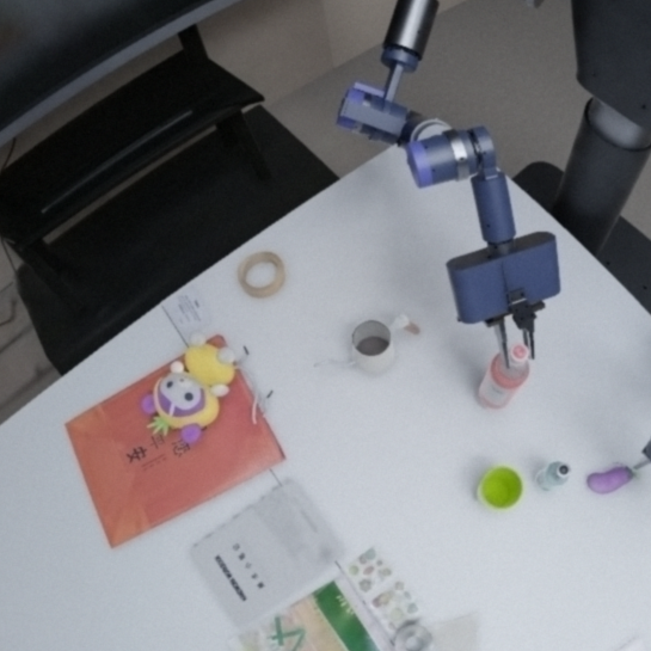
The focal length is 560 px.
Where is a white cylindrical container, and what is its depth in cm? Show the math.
Position in the image: (372, 342)
Endpoints: (353, 332), (386, 368)
Size in pixels = √((386 − 353)² + (368 − 332)²) = 49 px
Real size ≈ 9.4 cm
Distance = focal length × real size / size in pixels = 560 × 9.4 / 49 = 107.4 cm
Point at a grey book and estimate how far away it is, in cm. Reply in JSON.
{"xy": [241, 562], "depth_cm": 95.2}
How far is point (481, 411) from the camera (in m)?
1.00
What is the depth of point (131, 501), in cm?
103.1
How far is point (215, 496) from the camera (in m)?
1.01
